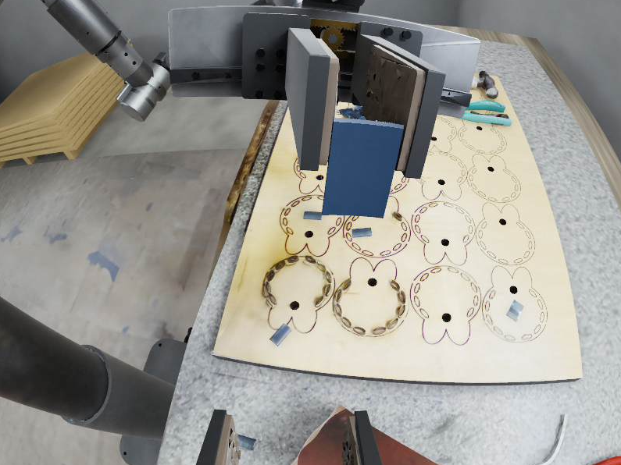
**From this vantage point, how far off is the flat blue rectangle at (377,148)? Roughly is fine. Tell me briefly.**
The camera is 8 cm from the flat blue rectangle at (377,148).

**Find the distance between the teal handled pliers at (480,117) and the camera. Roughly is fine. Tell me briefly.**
Maybe 50 cm.

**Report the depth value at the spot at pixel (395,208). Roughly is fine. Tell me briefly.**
Around 43 cm.

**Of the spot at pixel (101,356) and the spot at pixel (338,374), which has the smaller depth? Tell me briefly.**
The spot at pixel (338,374), it seems.

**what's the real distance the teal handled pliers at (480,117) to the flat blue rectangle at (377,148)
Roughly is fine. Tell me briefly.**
53 cm or so.

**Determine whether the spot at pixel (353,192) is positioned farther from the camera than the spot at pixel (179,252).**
no

